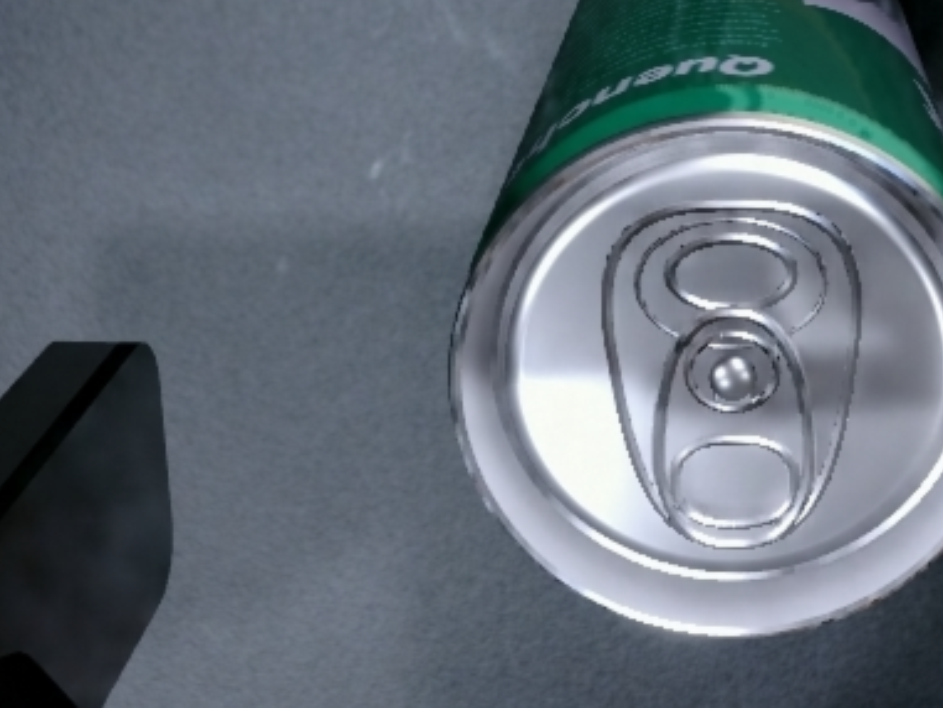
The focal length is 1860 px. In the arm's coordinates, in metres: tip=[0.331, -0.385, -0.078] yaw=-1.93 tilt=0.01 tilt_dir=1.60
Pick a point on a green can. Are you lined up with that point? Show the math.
Green can: at (632, 367)
Going straight down, the gripper lands at: (707, 347)
Gap right in the image ≈ -0.007 m
Gap up in the image ≈ -0.002 m
Image right, in the arm's axes = (cos(yaw), sin(yaw)) = (cos(-1.93), sin(-1.93)) = (-0.352, -0.936)
Image up, in the arm's axes = (-sin(yaw), cos(yaw)) = (0.936, -0.352)
Move = gap right × image right + gap up × image up = -0.007 × (-0.352, -0.936) + (-0.002) × (0.936, -0.352) = (0.001, 0.007) m
Goal = tip + move = (0.331, -0.385) + (0.001, 0.007) = (0.332, -0.378) m
Length of the move = √(0.001² + 0.007²) = 0.007 m
Lined up (within 0.02 m)? 0.007 < 0.02, so yes
